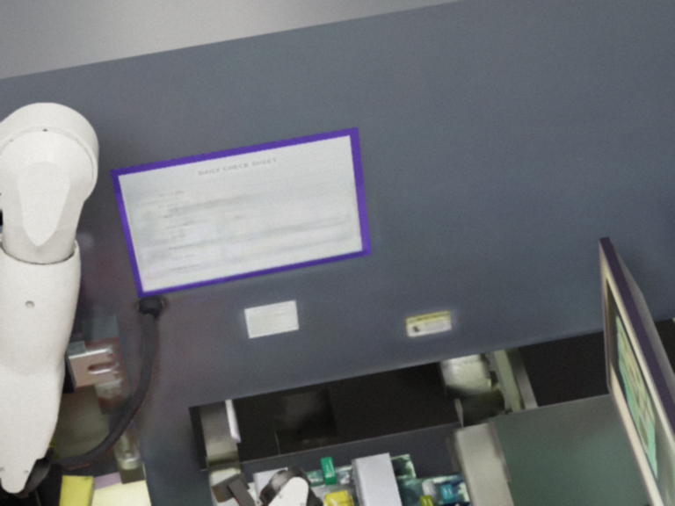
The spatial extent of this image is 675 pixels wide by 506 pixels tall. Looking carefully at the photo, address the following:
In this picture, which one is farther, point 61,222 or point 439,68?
point 439,68

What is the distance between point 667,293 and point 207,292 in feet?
2.268

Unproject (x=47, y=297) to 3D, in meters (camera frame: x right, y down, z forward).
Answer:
(-0.336, 0.051, 2.285)

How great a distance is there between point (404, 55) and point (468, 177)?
0.240m

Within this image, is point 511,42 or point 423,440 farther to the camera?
point 423,440

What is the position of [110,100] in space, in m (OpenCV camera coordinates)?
(-0.288, -0.193, 2.503)

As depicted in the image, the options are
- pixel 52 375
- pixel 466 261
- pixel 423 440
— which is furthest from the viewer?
pixel 423 440

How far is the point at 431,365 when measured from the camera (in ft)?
12.758

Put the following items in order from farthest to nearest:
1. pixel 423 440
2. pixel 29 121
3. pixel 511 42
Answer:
pixel 423 440, pixel 511 42, pixel 29 121

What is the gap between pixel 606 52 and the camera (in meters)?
2.591

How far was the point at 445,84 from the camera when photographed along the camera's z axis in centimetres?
258.1

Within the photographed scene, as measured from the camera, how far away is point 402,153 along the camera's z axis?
2.650 m

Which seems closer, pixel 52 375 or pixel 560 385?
pixel 52 375

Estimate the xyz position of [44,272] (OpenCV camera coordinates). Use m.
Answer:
(-0.337, 0.023, 2.271)

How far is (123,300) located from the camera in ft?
9.009

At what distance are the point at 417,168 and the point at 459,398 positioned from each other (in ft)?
1.575

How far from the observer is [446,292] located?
2848 mm

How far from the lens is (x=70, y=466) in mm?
2798

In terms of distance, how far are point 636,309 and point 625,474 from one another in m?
0.380

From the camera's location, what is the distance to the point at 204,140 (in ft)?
8.448

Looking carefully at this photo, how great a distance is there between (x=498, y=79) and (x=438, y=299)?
1.311 feet

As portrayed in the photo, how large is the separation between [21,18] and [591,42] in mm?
738

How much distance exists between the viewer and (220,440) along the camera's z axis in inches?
117.44
